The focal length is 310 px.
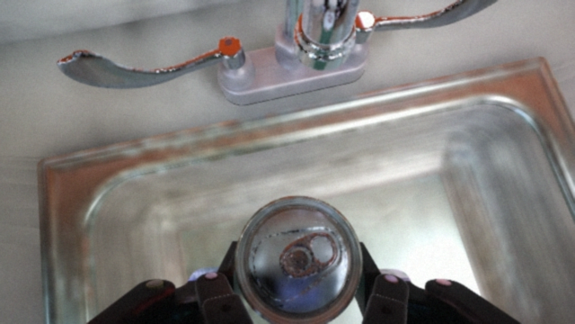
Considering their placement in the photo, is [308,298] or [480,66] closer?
[308,298]

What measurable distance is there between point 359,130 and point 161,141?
0.597ft

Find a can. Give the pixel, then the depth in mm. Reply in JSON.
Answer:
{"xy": [305, 240], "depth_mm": 132}

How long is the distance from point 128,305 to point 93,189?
205mm

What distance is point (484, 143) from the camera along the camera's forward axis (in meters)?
0.356

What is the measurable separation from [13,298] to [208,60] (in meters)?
0.245

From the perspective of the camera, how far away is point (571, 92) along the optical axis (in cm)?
29.6

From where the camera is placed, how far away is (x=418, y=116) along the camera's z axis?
292mm

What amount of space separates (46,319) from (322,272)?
246 mm

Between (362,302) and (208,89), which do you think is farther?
(208,89)

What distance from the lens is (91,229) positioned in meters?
0.266

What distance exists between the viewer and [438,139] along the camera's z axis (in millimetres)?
375

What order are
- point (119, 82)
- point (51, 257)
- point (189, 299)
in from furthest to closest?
point (51, 257) > point (119, 82) > point (189, 299)

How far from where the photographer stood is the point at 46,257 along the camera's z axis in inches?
9.99

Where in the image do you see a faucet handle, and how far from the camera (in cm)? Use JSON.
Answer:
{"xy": [371, 22], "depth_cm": 23.2}

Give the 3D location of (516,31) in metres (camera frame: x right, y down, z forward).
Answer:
(0.228, -0.130, 0.310)

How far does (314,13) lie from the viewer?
0.287 feet

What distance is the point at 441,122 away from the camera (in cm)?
33.0

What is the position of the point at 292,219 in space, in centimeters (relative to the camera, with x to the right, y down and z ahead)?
(0.2, 2.5, 13.6)
